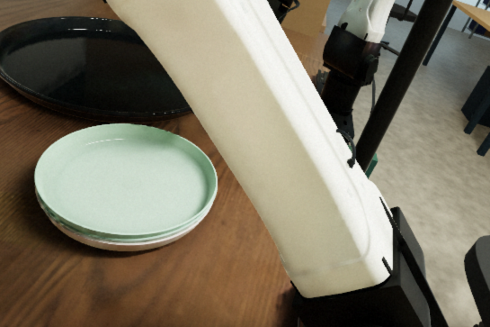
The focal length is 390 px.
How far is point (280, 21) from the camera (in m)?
0.428
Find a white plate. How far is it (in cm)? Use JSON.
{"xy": [130, 248], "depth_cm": 36.4}
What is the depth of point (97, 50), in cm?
70.8
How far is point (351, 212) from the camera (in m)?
0.193
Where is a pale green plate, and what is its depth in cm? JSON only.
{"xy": [85, 191], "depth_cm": 40.5}
